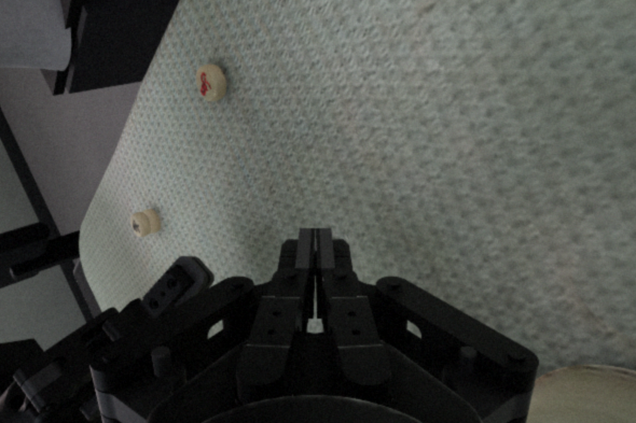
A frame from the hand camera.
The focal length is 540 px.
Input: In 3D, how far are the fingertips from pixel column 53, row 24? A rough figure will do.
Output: About 45 centimetres straight-line.
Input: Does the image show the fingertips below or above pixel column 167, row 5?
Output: The fingertips appear below pixel column 167, row 5 in the image.
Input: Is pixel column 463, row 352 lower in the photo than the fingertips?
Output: Yes.
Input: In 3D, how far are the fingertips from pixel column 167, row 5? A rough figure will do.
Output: About 45 centimetres straight-line.
